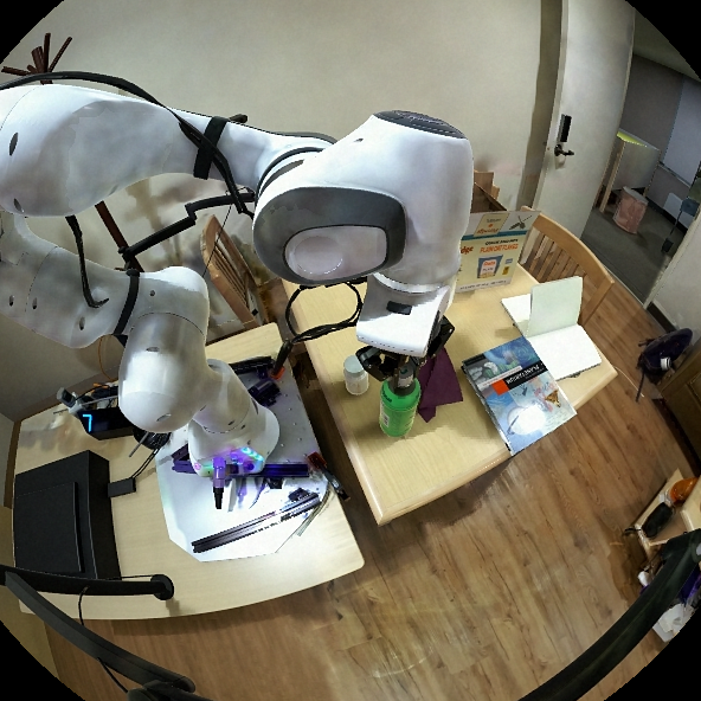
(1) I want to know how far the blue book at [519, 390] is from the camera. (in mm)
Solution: About 610 mm.
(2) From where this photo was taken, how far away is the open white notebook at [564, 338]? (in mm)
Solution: About 692 mm.
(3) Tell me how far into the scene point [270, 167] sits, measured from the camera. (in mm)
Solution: About 216 mm.
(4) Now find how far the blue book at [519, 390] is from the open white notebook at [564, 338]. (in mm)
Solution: About 252 mm.
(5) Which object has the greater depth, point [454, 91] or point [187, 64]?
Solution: Point [454, 91].
